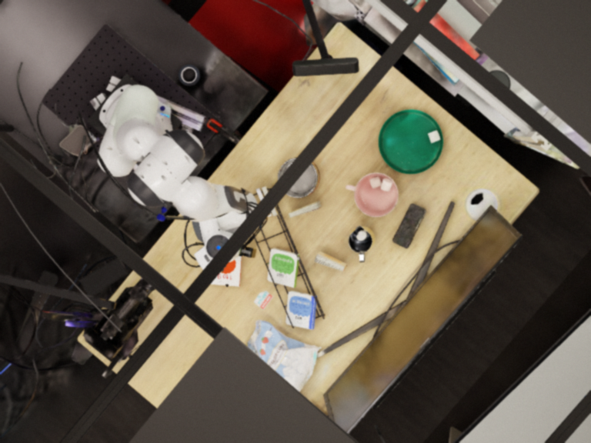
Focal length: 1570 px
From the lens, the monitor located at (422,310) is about 4.29 metres away.
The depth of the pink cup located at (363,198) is 4.54 metres.
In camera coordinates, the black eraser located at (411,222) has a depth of 4.51 metres.
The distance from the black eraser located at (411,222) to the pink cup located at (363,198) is 0.16 metres.
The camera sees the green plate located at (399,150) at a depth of 4.52 metres.
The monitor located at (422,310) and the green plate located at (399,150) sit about 0.51 metres from each other.
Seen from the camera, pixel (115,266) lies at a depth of 5.37 metres.
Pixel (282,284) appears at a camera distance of 4.56 metres.
